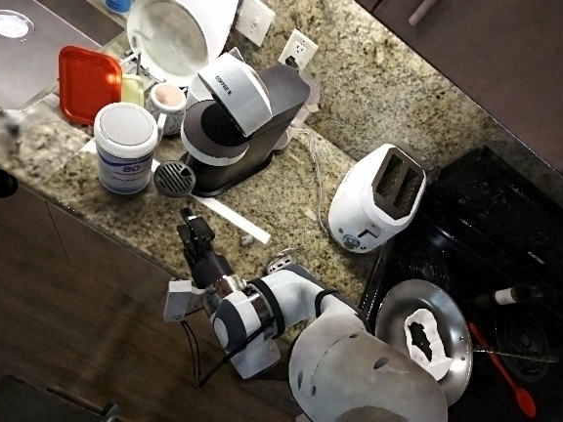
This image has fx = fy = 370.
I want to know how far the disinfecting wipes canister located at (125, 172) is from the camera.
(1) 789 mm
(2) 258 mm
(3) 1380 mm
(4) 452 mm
1
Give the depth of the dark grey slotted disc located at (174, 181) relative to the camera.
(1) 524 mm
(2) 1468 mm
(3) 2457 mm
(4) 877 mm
4
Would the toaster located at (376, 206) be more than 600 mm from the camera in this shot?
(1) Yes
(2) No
1
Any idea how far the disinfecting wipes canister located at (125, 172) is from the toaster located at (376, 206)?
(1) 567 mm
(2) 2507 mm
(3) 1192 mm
1
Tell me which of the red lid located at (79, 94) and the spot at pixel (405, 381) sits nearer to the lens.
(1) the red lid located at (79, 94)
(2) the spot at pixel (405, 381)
2
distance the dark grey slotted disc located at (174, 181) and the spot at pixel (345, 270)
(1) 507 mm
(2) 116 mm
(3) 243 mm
1
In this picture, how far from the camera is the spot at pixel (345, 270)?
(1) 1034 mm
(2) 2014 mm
1
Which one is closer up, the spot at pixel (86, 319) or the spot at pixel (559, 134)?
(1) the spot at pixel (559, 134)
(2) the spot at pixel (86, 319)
1
